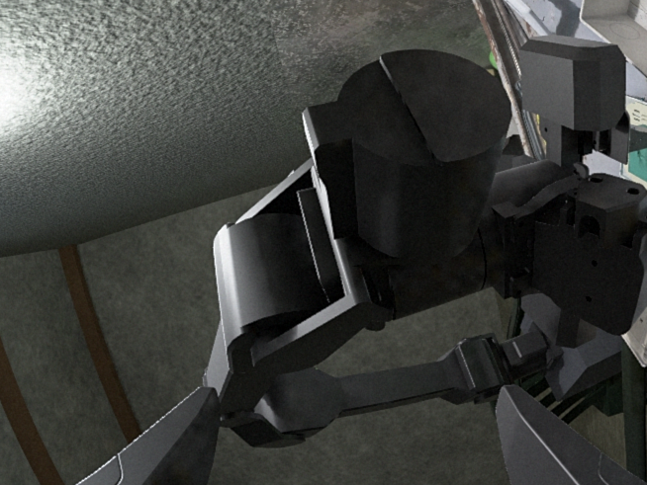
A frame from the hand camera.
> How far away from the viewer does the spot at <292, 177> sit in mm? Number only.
202
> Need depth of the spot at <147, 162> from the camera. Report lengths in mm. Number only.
969
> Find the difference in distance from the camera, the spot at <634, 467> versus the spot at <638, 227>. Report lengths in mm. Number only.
286
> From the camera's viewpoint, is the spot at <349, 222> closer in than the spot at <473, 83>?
no
